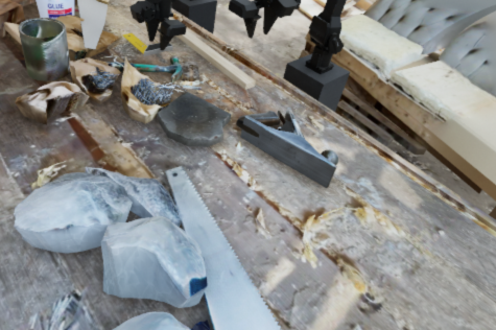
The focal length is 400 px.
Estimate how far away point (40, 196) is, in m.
0.63
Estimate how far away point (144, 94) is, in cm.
94.3
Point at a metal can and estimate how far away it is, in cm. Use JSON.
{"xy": [43, 61], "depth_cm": 93.3}
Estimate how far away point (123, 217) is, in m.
0.67
